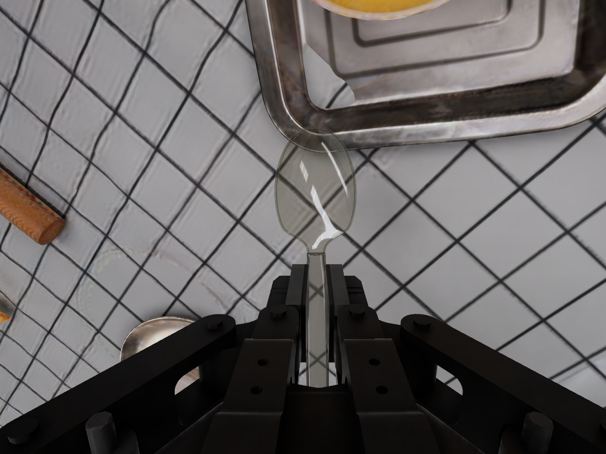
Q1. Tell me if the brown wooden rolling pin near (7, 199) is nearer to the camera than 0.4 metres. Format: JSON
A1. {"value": true}

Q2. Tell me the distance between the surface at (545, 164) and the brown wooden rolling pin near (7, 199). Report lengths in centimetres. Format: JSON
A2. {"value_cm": 37}

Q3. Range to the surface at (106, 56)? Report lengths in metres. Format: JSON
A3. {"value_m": 0.26}

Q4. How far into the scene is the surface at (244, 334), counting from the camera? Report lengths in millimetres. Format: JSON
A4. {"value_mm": 117}

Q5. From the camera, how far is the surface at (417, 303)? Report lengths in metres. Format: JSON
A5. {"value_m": 0.26}

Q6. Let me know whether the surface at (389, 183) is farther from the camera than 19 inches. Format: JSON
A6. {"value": false}

